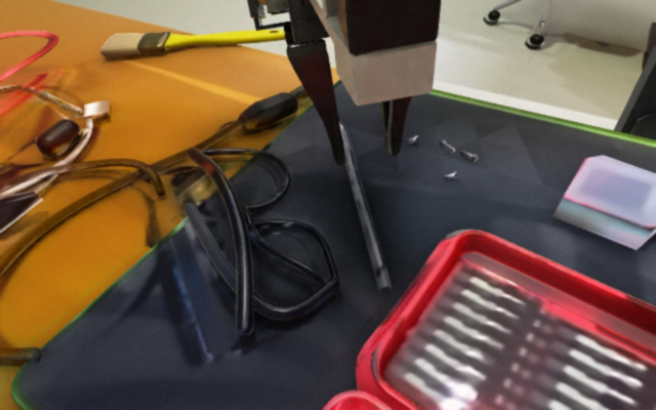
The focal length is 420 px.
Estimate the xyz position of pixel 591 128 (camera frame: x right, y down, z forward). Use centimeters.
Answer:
(18.5, -5.4, 29.6)

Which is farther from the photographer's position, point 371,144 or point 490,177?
point 371,144

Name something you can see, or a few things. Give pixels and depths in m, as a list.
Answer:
- small white box [617, 193]: 0.231 m
- black eyeglasses [244, 283]: 0.204 m
- thin grey rod [374, 244]: 0.231 m
- yellow handled brush [119, 43]: 0.436 m
- small silvery-white block [91, 115]: 0.348 m
- dark reddish-brown cylinder [63, 133]: 0.320 m

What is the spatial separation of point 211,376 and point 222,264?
5.4 centimetres

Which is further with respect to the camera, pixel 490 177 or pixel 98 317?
pixel 490 177

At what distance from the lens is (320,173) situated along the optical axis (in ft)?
0.93

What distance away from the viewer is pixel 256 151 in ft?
0.97

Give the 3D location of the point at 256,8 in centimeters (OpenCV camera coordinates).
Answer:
(-3.3, -9.1, 19.5)

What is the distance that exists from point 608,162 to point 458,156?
0.09 meters

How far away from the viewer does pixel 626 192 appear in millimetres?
231

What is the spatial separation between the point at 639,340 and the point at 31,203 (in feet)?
1.10

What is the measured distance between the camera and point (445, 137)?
301mm

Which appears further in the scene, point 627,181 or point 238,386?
point 627,181

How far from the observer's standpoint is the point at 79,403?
18.6 cm

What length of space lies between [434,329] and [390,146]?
0.369ft

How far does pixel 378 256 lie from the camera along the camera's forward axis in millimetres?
225

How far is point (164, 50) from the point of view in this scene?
0.44 meters

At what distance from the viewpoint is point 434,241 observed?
0.24 m
